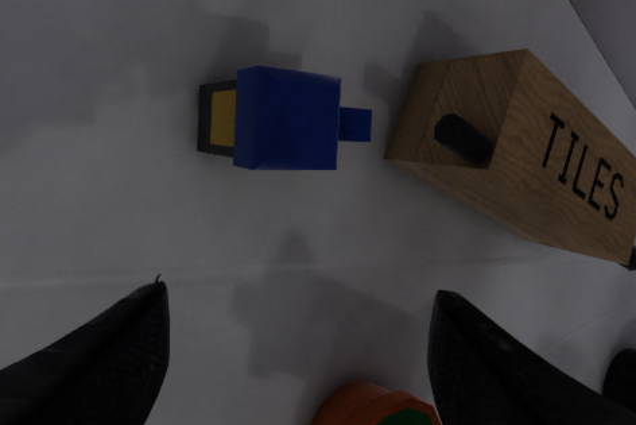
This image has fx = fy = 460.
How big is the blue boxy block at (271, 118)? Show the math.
True size: about 9.1 cm
Edge pixels: (198, 118), (371, 118)
Size in the image = 371 - 198 = 173 px
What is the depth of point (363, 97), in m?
0.31
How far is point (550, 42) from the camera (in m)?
0.43
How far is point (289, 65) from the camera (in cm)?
28.0
